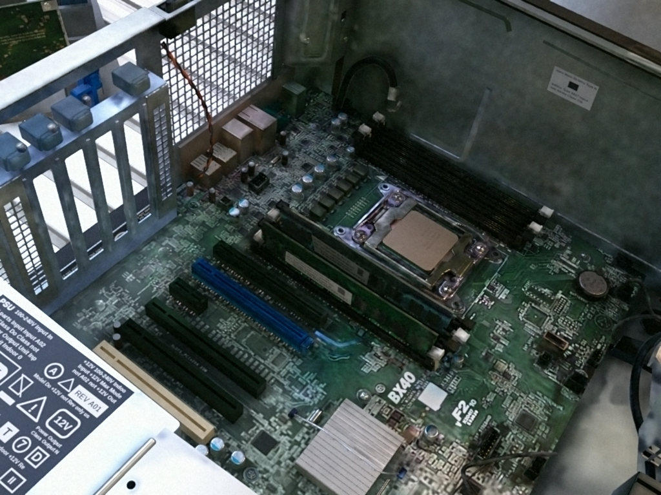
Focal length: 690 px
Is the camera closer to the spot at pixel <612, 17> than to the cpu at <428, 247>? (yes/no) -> no
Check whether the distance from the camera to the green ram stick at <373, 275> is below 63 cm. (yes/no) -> yes
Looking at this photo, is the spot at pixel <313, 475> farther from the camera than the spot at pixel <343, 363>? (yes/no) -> no
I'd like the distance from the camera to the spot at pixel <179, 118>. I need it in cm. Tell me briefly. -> The depth is 45.6 cm.
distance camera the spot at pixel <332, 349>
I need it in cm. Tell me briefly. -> The spot at pixel <332, 349> sits about 42.7 cm away.
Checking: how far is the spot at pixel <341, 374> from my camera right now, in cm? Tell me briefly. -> Somewhere near 41.7 cm.
